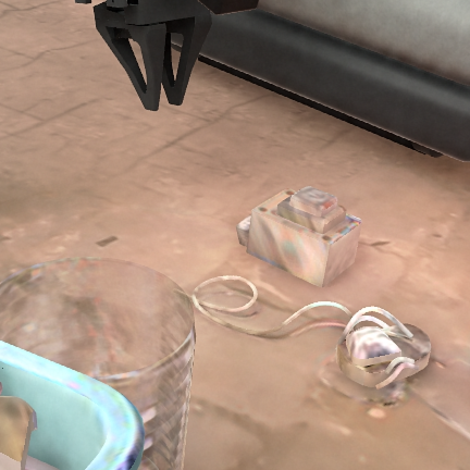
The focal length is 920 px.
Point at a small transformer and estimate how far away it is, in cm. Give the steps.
Pixel: (274, 225)
Opposite edges: (254, 207), (355, 255)
Size in pixels = sqrt((355 - 254)^2 + (255 - 207)^2) = 112 px
True size: about 9.0 cm
Distance from the camera = focal length * true size / size in pixels = 920 * 9.0 / 112 = 73.9 cm
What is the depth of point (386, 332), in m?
0.654
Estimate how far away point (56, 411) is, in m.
0.353
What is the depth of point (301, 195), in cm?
71.2
